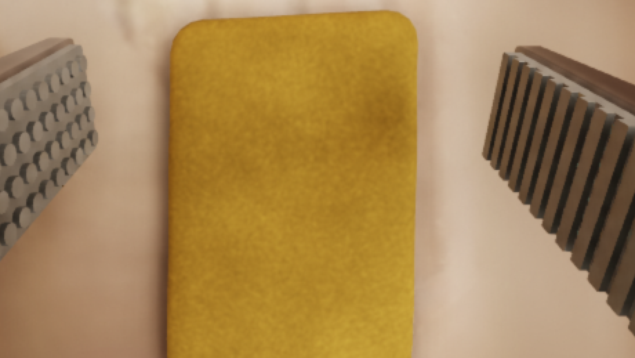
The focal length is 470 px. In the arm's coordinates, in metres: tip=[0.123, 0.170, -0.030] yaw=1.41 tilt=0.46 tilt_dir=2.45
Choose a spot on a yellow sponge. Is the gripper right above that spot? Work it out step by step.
Yellow sponge: pixel (282, 241)
Where the gripper would land: (268, 90)
Error right in the picture: about 0.006 m
Error up in the picture: about -0.042 m
Picture right, in the arm's axes = (cos(yaw), sin(yaw)) = (cos(1.41), sin(1.41)) = (0.160, 0.987)
Picture up, in the arm's axes = (-sin(yaw), cos(yaw)) = (-0.987, 0.160)
Move = error right * picture right + error up * picture up = 0.006 * (0.160, 0.987) + (-0.042) * (-0.987, 0.160) = (0.042, -0.001) m
Goal = tip + move = (0.123, 0.170) + (0.042, -0.001) = (0.165, 0.169) m
Distance to move = sqrt(0.042^2 + (-0.001)^2) = 0.042 m
Lined up (within 0.02 m)? 0.042 >= 0.02, so no
